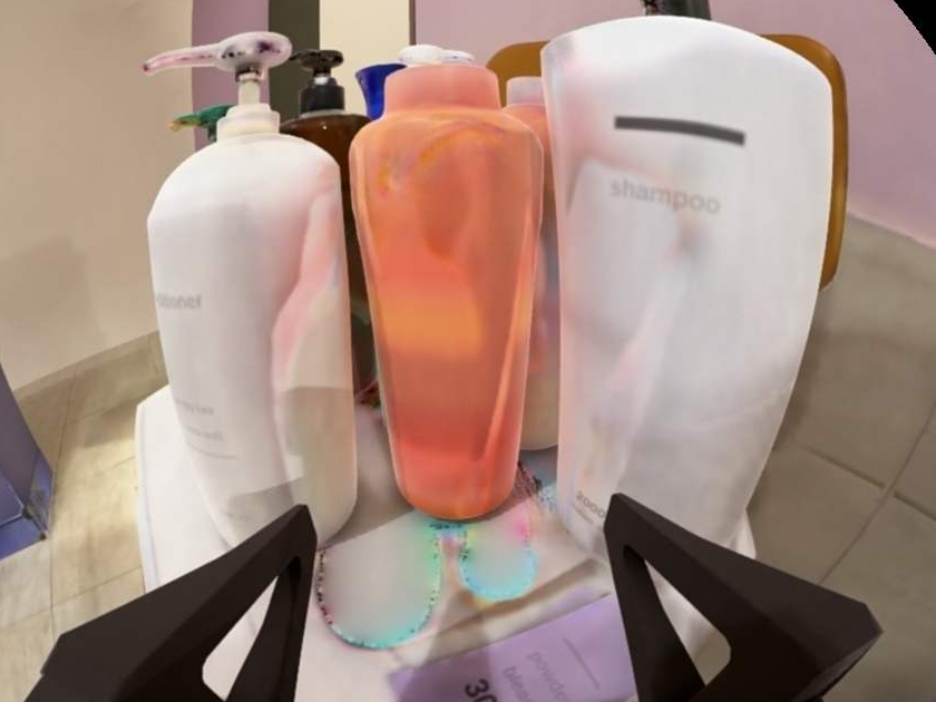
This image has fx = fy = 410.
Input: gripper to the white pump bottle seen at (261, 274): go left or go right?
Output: left
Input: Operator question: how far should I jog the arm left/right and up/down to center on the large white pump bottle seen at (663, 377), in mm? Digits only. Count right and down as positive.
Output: (67, -30)
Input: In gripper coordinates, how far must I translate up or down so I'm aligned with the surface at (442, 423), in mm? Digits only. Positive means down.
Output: 12
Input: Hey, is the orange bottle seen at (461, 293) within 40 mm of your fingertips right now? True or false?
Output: False.
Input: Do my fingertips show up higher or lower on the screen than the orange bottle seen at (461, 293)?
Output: Lower.
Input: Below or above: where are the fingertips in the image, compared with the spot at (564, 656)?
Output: Above.
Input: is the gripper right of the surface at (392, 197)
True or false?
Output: True.
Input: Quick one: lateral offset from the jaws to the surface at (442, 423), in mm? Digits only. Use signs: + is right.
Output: -5
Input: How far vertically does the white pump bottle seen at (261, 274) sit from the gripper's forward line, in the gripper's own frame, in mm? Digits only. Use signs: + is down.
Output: -59
